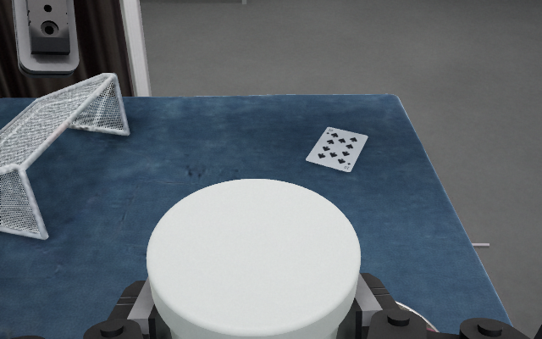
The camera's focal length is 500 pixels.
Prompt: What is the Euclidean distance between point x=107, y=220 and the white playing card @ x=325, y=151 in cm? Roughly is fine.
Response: about 27 cm

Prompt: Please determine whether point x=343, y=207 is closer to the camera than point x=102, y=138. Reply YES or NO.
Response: YES

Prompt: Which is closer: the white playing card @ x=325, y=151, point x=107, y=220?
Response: point x=107, y=220

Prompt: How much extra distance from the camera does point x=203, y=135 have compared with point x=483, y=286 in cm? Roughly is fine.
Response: about 19 cm

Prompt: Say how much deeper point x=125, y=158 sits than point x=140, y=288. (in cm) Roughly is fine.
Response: about 46 cm

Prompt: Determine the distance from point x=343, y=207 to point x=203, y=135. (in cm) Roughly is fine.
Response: about 21 cm

